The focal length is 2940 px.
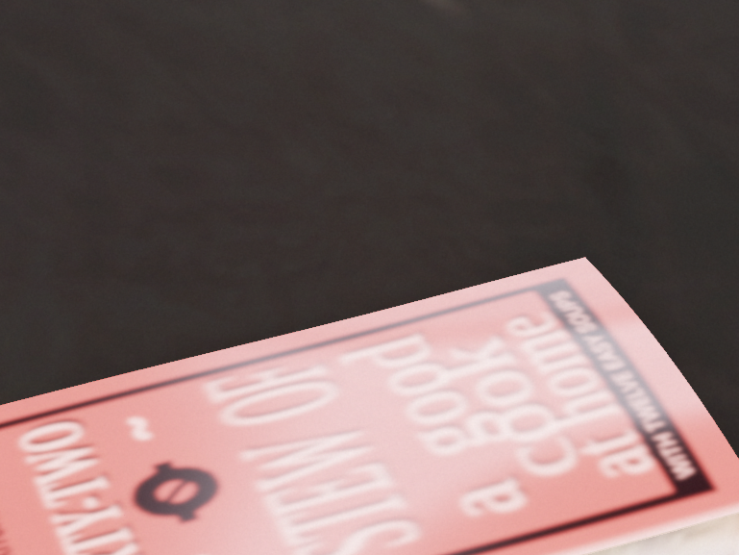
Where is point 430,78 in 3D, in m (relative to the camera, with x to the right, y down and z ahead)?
(0.017, -0.055, 0.808)

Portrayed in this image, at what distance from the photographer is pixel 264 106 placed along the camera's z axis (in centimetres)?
79.4

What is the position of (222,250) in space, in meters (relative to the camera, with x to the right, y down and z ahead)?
(-0.037, -0.007, 0.745)

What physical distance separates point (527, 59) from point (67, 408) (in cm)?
20.9

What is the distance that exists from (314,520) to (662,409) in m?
0.087

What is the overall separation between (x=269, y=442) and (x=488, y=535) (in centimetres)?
5.5

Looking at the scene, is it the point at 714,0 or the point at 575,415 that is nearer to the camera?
the point at 575,415

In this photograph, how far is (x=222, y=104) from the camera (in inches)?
31.27

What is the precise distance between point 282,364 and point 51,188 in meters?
0.111

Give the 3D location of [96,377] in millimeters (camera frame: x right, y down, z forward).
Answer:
(-65, 24, 705)

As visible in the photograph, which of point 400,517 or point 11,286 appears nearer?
point 400,517

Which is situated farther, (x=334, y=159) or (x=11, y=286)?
(x=334, y=159)

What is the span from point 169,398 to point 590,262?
13.2cm

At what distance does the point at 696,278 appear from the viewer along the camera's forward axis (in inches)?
29.33

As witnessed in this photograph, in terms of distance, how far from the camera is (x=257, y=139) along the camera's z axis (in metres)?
0.782

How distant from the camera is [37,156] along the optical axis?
772 millimetres

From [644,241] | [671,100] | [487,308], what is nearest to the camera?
[487,308]

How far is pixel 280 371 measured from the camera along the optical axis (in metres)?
0.678

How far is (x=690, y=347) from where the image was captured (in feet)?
2.374

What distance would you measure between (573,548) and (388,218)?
14.6 cm

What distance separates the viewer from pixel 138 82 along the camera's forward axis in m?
0.800

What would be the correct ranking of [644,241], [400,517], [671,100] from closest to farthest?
1. [400,517]
2. [644,241]
3. [671,100]

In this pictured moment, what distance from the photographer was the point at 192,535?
63.5 cm
